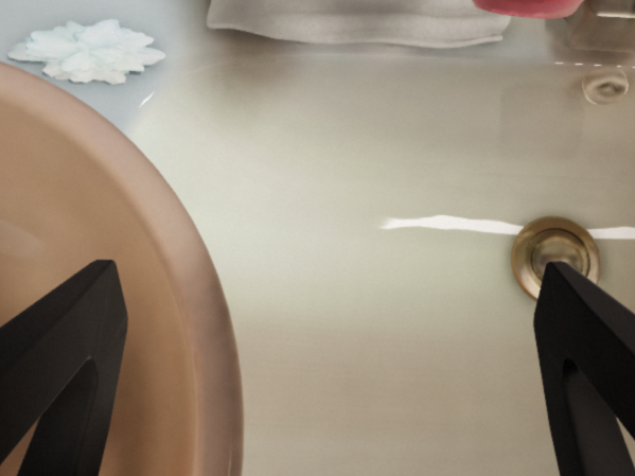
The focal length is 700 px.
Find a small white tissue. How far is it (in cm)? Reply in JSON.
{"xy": [107, 46], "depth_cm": 36.5}
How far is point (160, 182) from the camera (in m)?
0.25
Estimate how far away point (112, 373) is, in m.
0.11
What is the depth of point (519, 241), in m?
0.48
